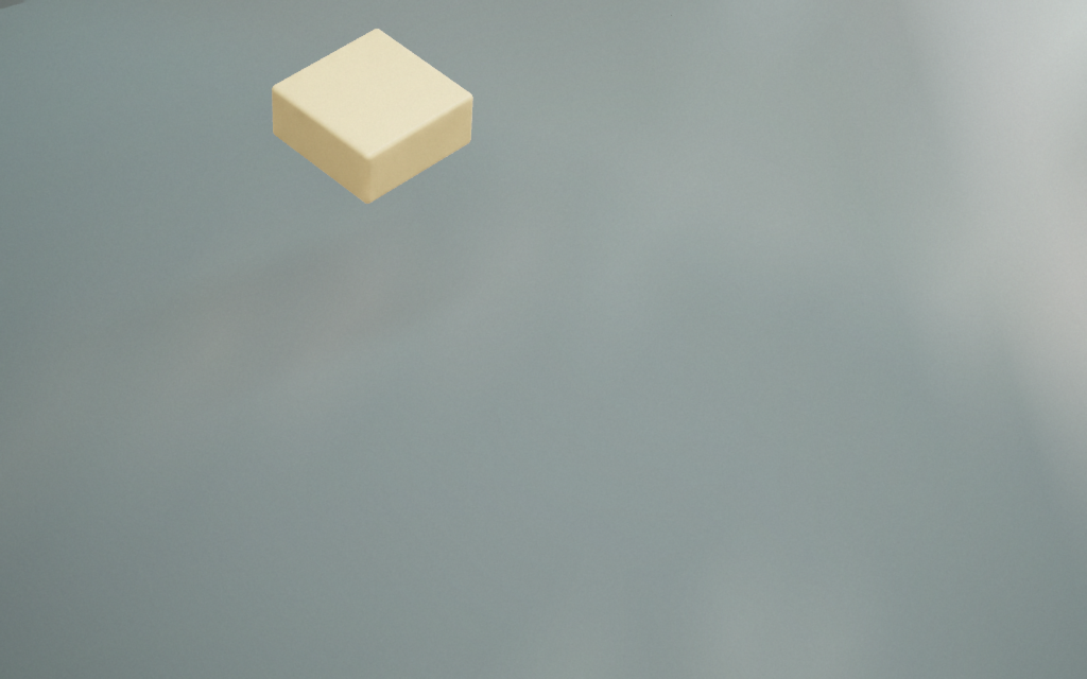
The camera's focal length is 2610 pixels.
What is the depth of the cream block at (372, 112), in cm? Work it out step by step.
True span ≈ 3.2 cm
Edge pixels: (302, 155), (440, 72)
Span in the image = √((440 - 302)² + (155 - 72)²) = 161 px
Distance from the camera = focal length · true span / span in the image = 2610 · 3.2 / 161 = 51.9 cm
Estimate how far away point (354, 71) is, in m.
0.53
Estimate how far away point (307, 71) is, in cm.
52.4
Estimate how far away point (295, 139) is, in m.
0.52
